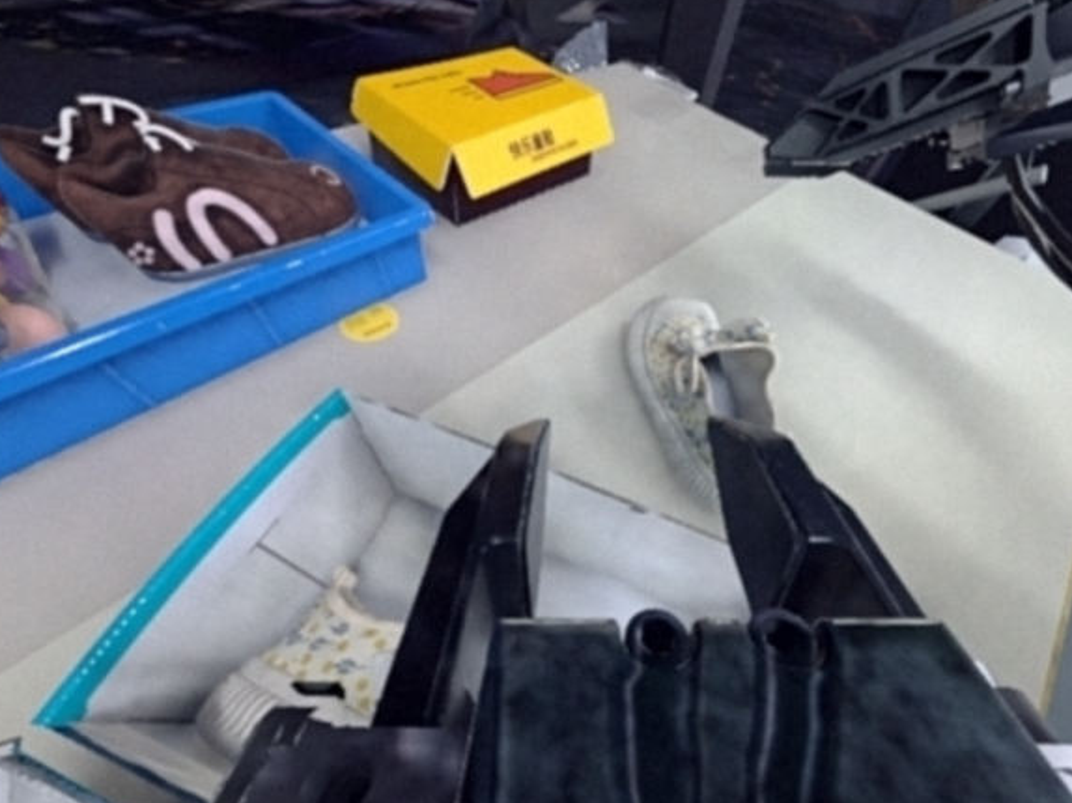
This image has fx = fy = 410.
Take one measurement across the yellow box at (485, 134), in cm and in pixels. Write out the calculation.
True size ≈ 16.6 cm
Endpoints: (466, 58), (505, 208)
Size in the image = √((505 − 466)² + (208 − 58)²) = 155 px
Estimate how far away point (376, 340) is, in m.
0.328
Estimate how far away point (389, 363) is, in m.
0.318
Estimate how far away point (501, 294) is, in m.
0.373
